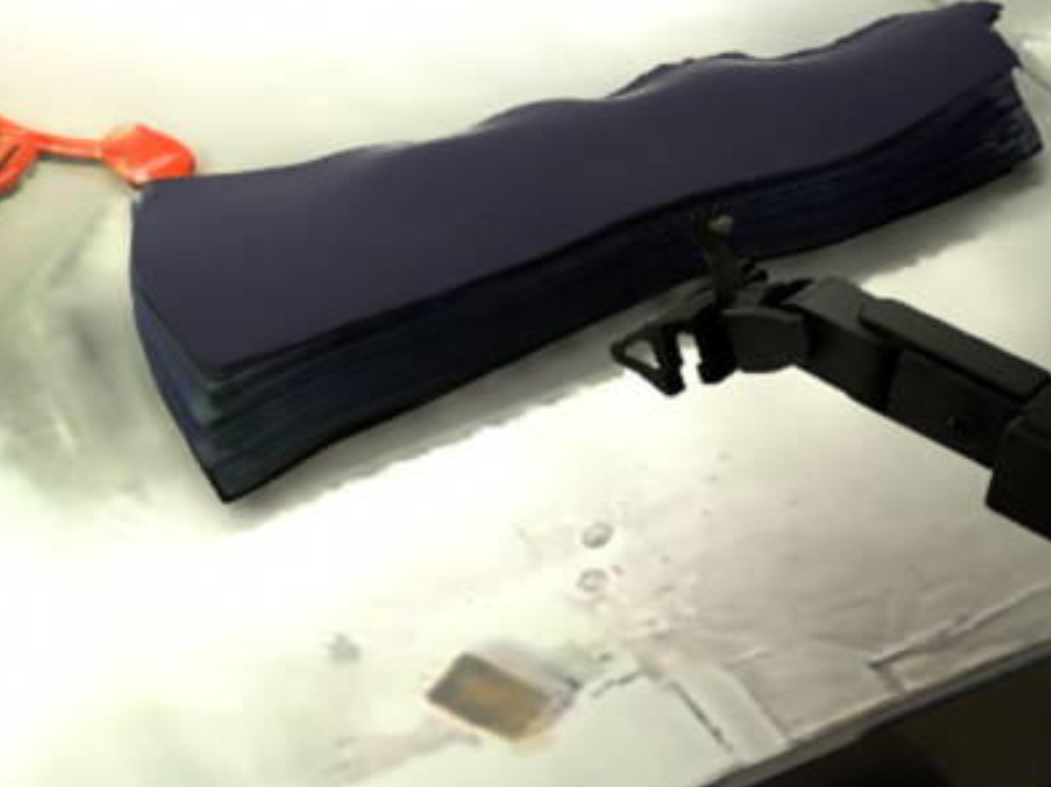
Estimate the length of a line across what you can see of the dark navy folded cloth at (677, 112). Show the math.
True size ≈ 95.8 cm
Edge pixels: (145, 290), (1001, 5)
Apparent size = √((1001 − 145)² + (290 − 5)²) = 902 px
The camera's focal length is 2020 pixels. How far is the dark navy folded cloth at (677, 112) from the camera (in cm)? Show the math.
Depth = focal length × true size / apparent size = 2020 × 95.8 / 902 = 214.5 cm
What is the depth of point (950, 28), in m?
2.12
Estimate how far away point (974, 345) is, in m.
1.54
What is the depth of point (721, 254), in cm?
167.9
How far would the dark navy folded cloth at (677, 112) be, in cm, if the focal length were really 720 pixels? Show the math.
Depth = focal length × true size / apparent size = 720 × 95.8 / 902 = 76.5 cm
